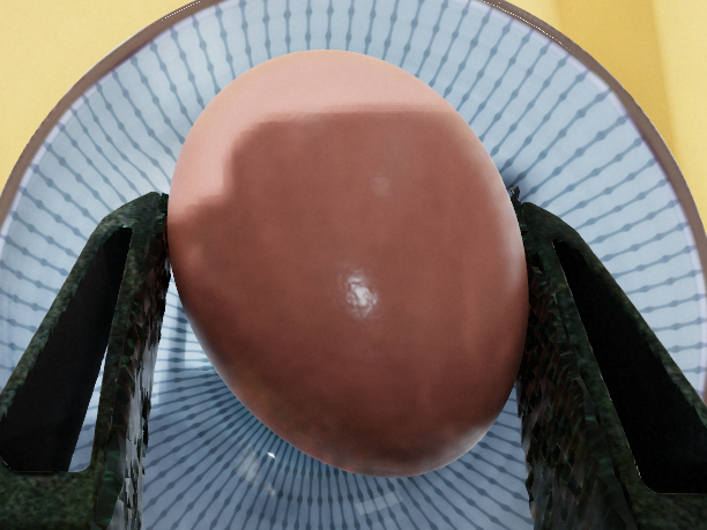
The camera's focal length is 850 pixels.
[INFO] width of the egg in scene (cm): 4
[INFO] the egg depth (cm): 9
